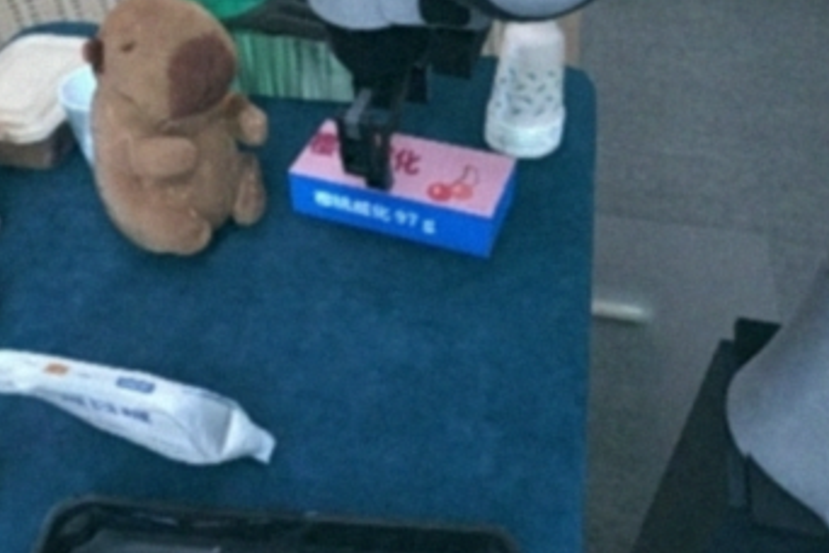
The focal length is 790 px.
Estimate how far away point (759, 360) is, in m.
0.521
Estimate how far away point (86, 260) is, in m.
0.682
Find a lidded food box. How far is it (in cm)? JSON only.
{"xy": [39, 156], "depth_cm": 75.4}
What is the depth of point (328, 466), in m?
0.527
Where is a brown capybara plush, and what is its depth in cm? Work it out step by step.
Pixel: (156, 56)
Edge pixels: (89, 128), (263, 113)
Apparent span = √((263 − 89)² + (128 − 113)²) = 175 px
Physical span ≈ 13.5 cm
Distance from the camera = focal length × physical span / apparent span = 790 × 13.5 / 175 = 60.9 cm
